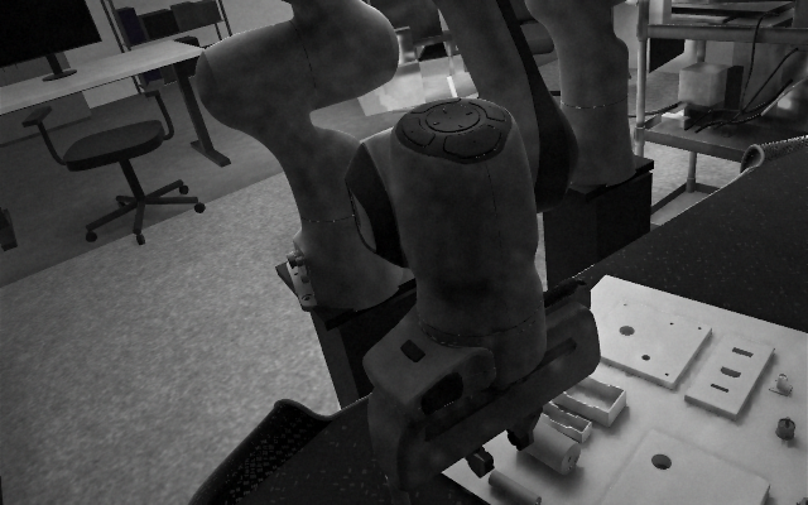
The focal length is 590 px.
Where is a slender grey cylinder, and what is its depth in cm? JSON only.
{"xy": [532, 498], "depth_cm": 53.7}
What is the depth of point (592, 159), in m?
1.021
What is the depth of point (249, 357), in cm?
211.8
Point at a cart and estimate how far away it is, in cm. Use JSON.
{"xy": [711, 144], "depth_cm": 178.3}
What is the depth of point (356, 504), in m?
0.590
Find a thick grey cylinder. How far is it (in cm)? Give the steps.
Position in the image: (557, 453)
Edges: (545, 463), (562, 433)
Span in pixels = √((562 − 545)² + (463 − 433)²) = 34 px
Real span ≈ 3.3 cm
Depth = focal length × real span / span in pixels = 590 × 3.3 / 34 = 57.3 cm
